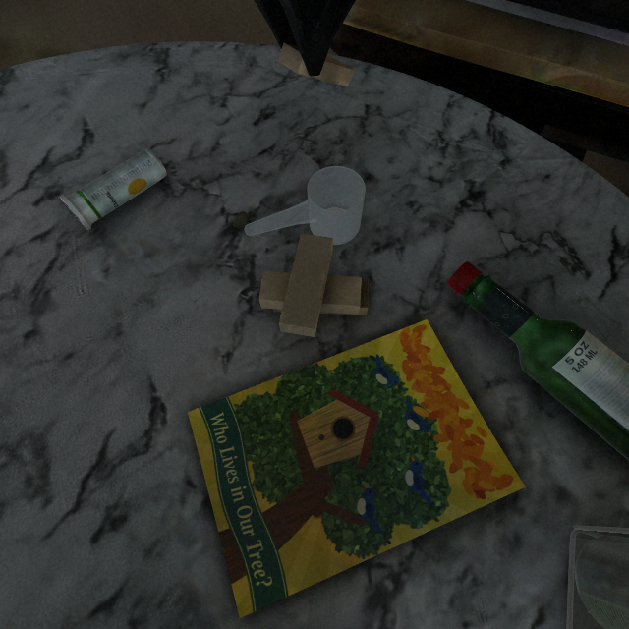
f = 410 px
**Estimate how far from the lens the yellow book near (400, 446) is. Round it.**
About 28 cm.

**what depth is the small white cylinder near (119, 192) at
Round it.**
About 36 cm.

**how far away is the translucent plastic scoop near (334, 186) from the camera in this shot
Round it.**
About 35 cm.

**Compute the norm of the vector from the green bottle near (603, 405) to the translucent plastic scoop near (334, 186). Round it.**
About 25 cm.

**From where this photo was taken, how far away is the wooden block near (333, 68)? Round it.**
About 36 cm.

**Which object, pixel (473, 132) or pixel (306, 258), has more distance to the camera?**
Pixel (473, 132).

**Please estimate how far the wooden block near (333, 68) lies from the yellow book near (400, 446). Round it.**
About 32 cm.

